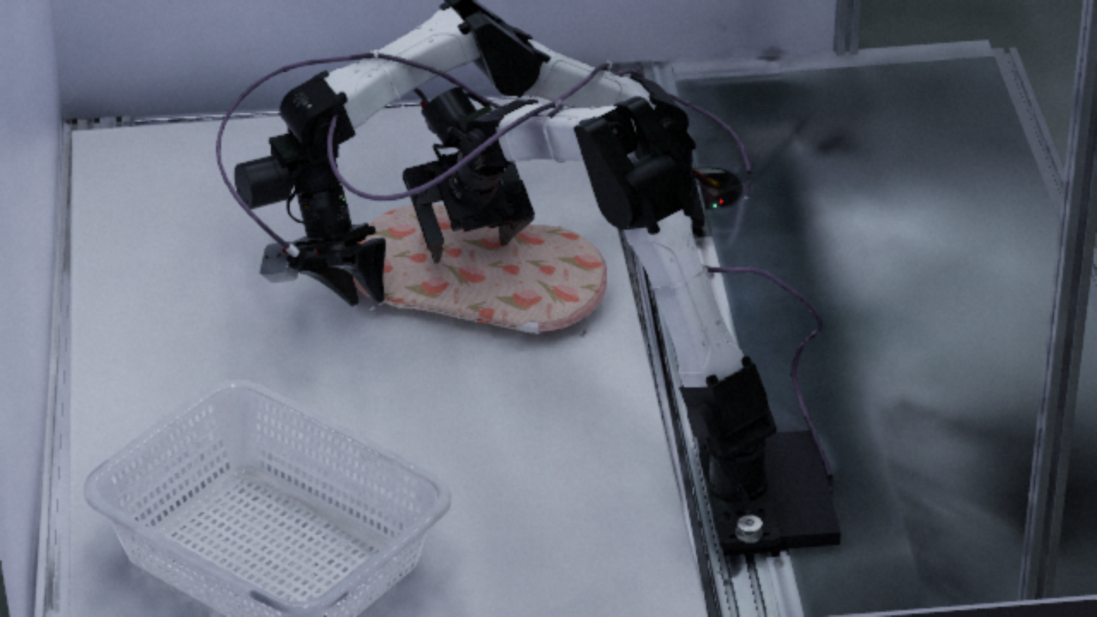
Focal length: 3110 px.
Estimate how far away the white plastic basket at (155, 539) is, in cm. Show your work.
Physical span: about 33.7 cm
Edges: (135, 438), (397, 581)
Apparent span = sqrt((397 - 135)^2 + (581 - 438)^2) = 298 px
Distance from the camera = focal length * physical span / apparent span = 3110 * 33.7 / 298 = 351.7 cm
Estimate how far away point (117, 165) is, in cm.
411.8
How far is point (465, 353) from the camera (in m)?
3.793
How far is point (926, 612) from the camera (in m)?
2.070
